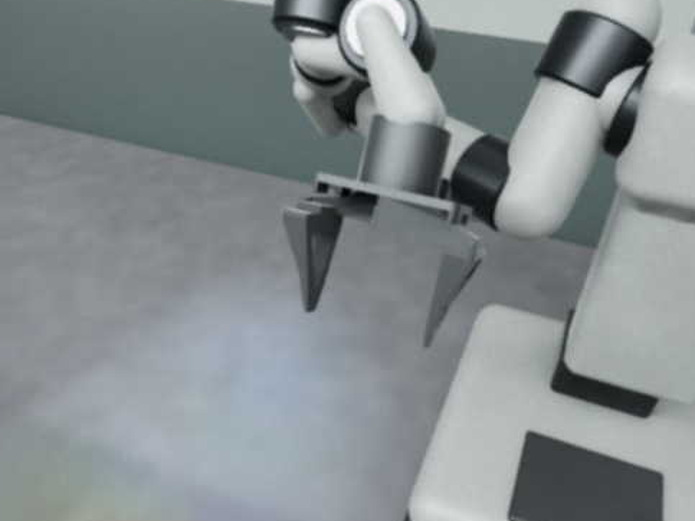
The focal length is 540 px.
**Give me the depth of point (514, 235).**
Its depth is about 540 millimeters.

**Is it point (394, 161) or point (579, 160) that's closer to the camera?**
Point (394, 161), it seems.

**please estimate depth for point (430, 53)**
Somewhere near 377 millimeters.

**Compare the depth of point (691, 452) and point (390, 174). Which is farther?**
I'd go with point (691, 452).

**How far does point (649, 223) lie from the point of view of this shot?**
Somewhere near 517 millimeters.

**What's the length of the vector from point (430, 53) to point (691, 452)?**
I'd say 750 millimeters.

